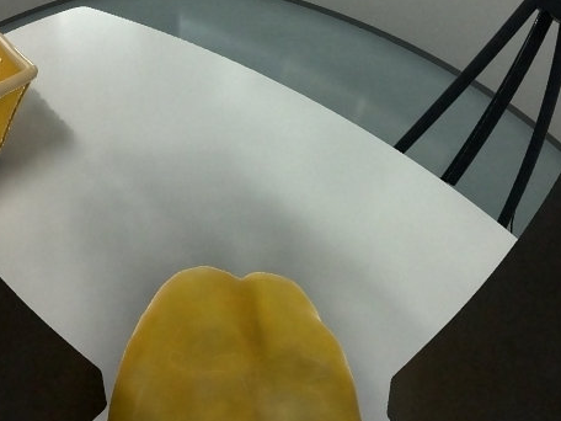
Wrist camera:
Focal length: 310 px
what depth is the spot at (x=75, y=17) at
In cm, please. Round it. Digits only.
39
Of the two, the spot at (x=394, y=223) and the spot at (x=234, y=65), which one is farther back?
spot at (x=234, y=65)
Tell me the distance from the viewpoint to the spot at (x=250, y=117). In cm, please. Round it. Digits only.
24
Which one is more in the foreground, the spot at (x=303, y=129) or the spot at (x=252, y=299)?
spot at (x=252, y=299)
